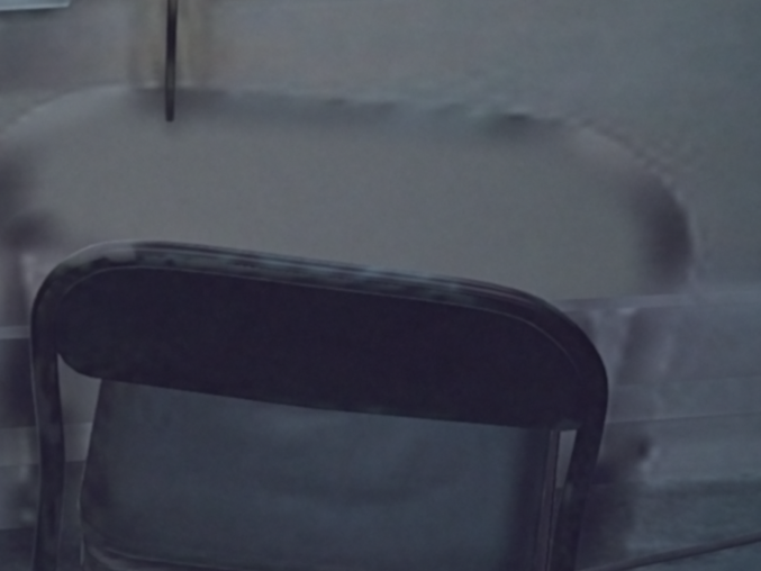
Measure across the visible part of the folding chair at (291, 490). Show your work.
True size: about 42.2 cm
Endpoints: (39, 454), (579, 533)
Size in the image = sqrt((579 - 39)^2 + (533 - 454)^2) = 546 px
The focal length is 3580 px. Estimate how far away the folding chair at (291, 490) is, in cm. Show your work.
Depth = focal length * true size / size in the image = 3580 * 42.2 / 546 = 276.7 cm
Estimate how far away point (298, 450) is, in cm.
295.1
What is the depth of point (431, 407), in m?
2.692
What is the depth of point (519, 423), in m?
2.685
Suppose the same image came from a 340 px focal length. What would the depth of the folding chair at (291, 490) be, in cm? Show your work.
Depth = focal length * true size / size in the image = 340 * 42.2 / 546 = 26.3 cm
